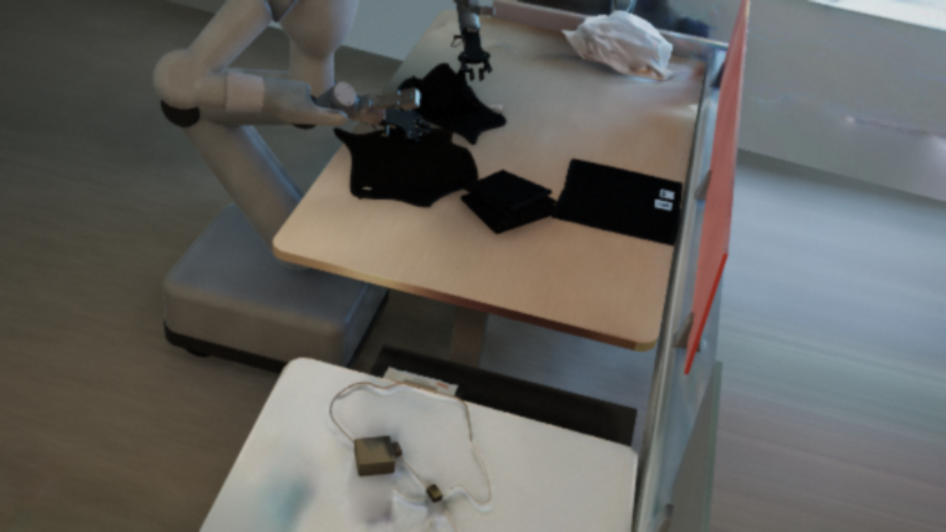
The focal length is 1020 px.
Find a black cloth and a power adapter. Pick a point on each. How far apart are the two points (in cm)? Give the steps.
Black cloth: pixel (615, 198), depth ≈ 266.5 cm
Power adapter: pixel (371, 460), depth ≈ 180.8 cm
Offset across the image ≈ 75.8 cm
Depth offset = 266.5 - 180.8 = 85.7 cm
Straight-line distance = √(offset across the image² + depth offset²) = √(75.8² + 85.7²) = 114.4 cm
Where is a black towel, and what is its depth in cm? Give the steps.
Location: (456, 92)
Edges: (433, 68), (460, 115)
Size in pixels = √((460 - 433)² + (115 - 68)²) = 54 px
Real size ≈ 14.8 cm
Distance = focal length · real size / size in pixels = 1020 · 14.8 / 54 = 279.6 cm
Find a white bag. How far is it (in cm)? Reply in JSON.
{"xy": [624, 31], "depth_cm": 325.3}
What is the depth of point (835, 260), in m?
3.883
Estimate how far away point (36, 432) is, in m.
2.785
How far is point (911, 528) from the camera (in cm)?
285.9
